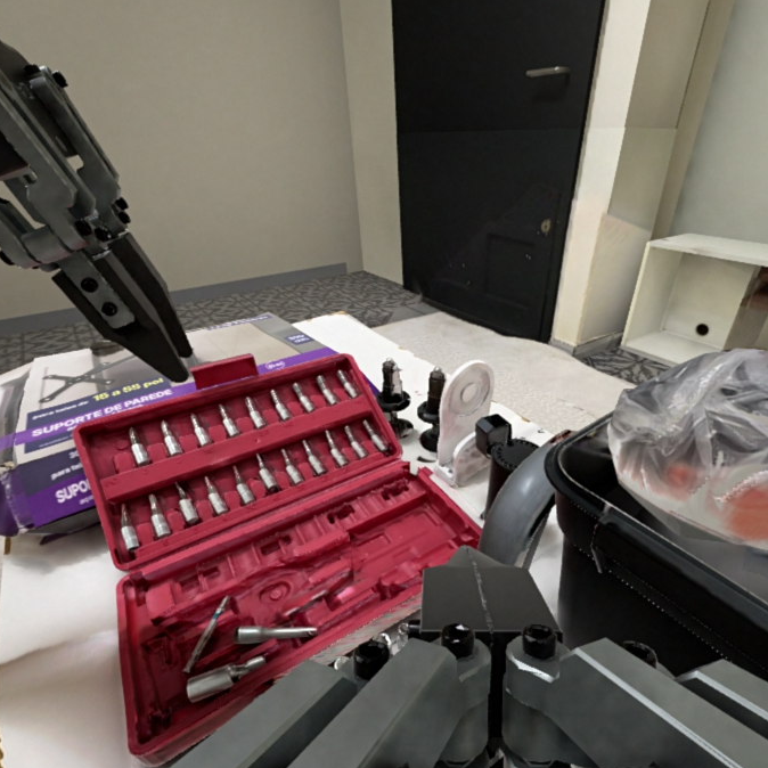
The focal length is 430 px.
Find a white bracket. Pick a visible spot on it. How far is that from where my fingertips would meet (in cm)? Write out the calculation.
Where the fingertips would meet: pixel (464, 552), depth ≈ 13.6 cm
White bracket: pixel (462, 399), depth ≈ 39.3 cm
Forward = object depth - fingertip depth = 39.3 - 13.6 = 25.7 cm
Right of the fingertips ≈ 1.8 cm
Down from the fingertips ≈ -7.0 cm
Straight-line distance = sqrt(forward^2 + right^2 + down^2) = sqrt(25.7^2 + 1.8^2 + (-7.0)^2) = 26.7 cm
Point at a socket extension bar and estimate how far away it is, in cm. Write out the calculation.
Location: (286, 632)
Opposite edges: (232, 635), (318, 634)
Apparent span = sqrt((318 - 232)^2 + (635 - 634)^2) = 86 px
True span ≈ 5.1 cm
Distance from the camera = focal length * true span / apparent span = 430 * 5.1 / 86 = 25.5 cm
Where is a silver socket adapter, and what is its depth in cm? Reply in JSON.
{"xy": [210, 680], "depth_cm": 23.5}
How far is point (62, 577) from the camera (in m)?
0.317
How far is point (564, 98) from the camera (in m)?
1.498
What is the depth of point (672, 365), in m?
1.769
